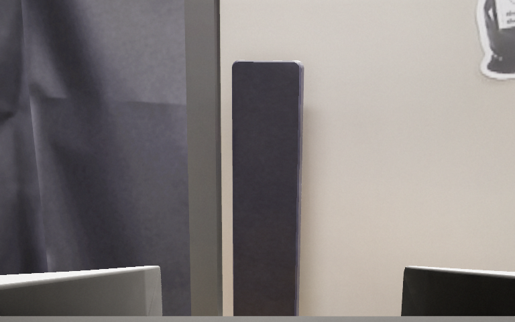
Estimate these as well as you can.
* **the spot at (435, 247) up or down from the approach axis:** down
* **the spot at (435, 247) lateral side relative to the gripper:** right
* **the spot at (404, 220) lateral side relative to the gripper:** right
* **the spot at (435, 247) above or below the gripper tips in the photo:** above
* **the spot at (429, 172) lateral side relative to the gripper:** right
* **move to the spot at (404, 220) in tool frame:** 0.062 m right, 0.021 m down, 0.118 m forward
